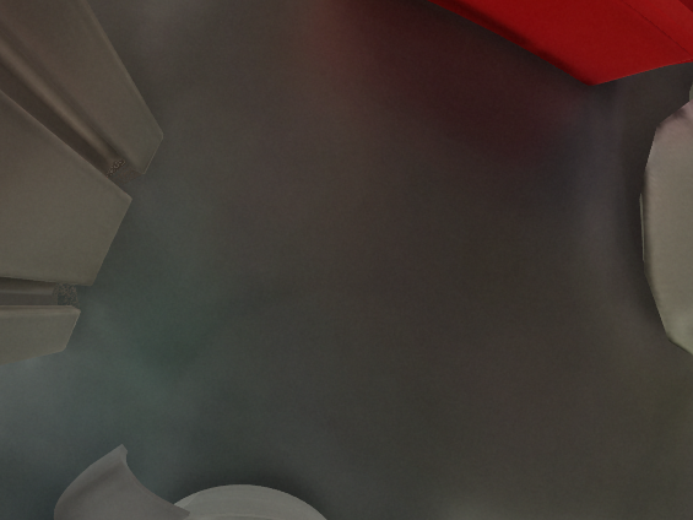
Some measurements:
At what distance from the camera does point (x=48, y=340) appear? 13.1 cm
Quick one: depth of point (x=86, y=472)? 11.4 cm
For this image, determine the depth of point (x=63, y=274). 12.5 cm
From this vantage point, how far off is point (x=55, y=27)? 7.3 cm
